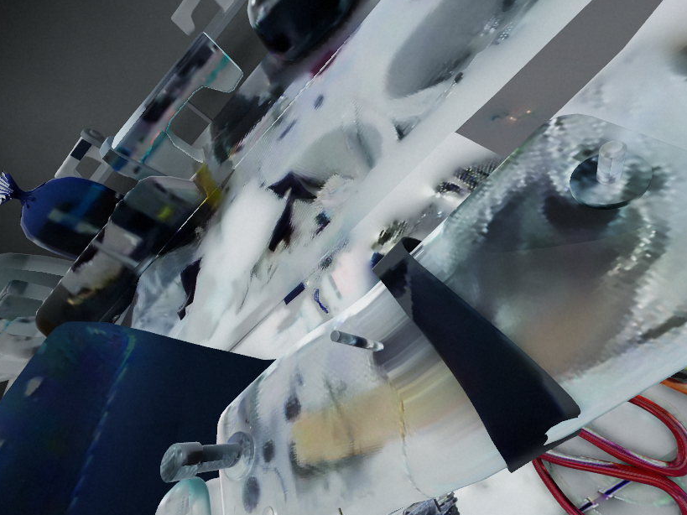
Tell me how far into the scene the black strap at [523, 388] sits, measured from the camera.
0.084 metres
Relative to the camera, is the surface at [228, 463] farther off than the surface at [346, 259]? Answer yes or no.
no
I want the depth gap: how far behind the surface at [499, 507] is the surface at [64, 219]?
0.755 metres
checking depth order, the surface at [176, 247] or the surface at [231, 419] nearer the camera?
the surface at [231, 419]
i need the depth for the surface at [578, 209]
0.092 metres
Say how far the surface at [228, 463] is from the black strap at [523, 388].
0.128 metres
Kindly provide the distance between the surface at [578, 209] and the surface at [346, 259].
0.361 metres
